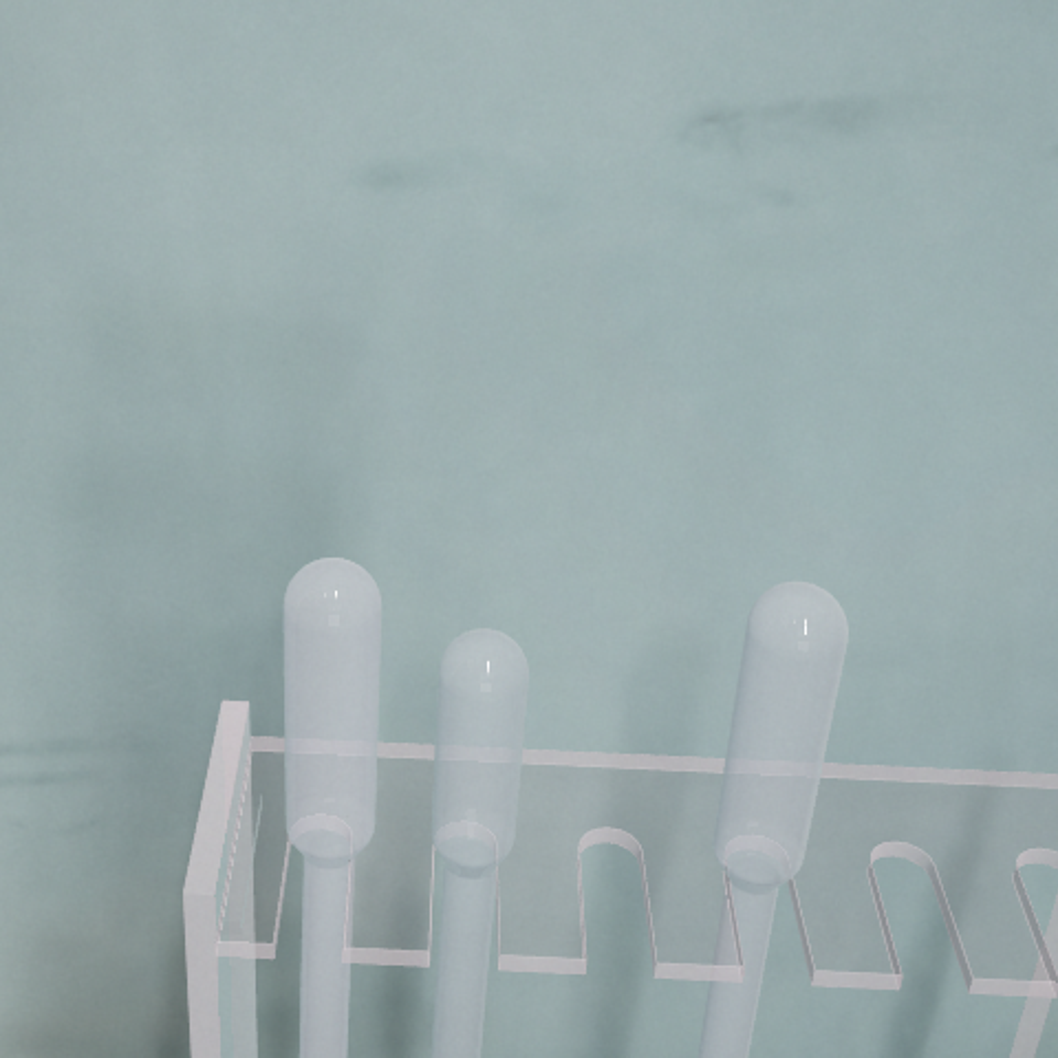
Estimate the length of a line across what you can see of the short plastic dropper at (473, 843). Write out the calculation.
Real span ~ 1.2 cm
Endpoints: (432, 840), (511, 847)
Span in pixels = sqrt((511 - 432)**2 + (847 - 840)**2) = 79 px
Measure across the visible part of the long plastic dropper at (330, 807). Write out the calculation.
Real span ~ 1.4 cm
Endpoints: (287, 807), (374, 807)
Span in pixels = 374 - 287 = 87 px
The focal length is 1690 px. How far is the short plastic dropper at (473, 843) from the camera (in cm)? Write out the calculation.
Distance = focal length * real span / span in pixels = 1690 * 1.2 / 79 = 25.7 cm
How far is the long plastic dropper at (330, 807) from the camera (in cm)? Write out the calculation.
Distance = focal length * real span / span in pixels = 1690 * 1.4 / 87 = 27.2 cm
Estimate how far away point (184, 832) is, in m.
0.333
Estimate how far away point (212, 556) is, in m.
0.299
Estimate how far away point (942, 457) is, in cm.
29.5
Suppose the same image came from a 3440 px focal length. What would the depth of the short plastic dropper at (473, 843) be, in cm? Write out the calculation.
Distance = focal length * real span / span in pixels = 3440 * 1.2 / 79 = 52.3 cm
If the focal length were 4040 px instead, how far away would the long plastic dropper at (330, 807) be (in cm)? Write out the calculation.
Distance = focal length * real span / span in pixels = 4040 * 1.4 / 87 = 65.0 cm
